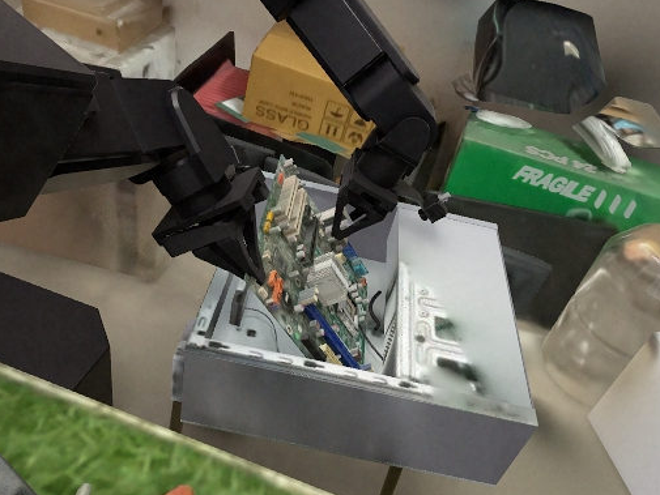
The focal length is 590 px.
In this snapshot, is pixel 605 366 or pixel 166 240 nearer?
pixel 166 240

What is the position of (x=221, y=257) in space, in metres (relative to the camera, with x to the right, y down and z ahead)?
(-0.100, 0.010, 0.544)

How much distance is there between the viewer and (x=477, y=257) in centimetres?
79.2

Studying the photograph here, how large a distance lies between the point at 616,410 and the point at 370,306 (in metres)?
0.75

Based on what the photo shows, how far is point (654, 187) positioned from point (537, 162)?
0.918 feet

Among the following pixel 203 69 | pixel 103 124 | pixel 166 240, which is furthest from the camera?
pixel 203 69

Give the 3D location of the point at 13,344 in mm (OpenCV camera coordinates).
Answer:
(-483, 148, 902)

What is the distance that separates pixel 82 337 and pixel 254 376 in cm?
47.1

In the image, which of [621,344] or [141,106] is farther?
[621,344]

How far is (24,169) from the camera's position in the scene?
0.980ft

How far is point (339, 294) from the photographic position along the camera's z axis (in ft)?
2.26

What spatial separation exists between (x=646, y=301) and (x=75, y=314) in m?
1.07

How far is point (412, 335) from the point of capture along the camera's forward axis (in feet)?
2.15

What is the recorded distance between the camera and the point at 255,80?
1.42 m

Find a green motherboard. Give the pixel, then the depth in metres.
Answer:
(289,221), 0.664 metres

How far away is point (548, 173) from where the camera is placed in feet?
4.51

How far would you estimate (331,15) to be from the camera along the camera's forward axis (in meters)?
0.65

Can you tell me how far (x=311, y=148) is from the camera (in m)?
1.55
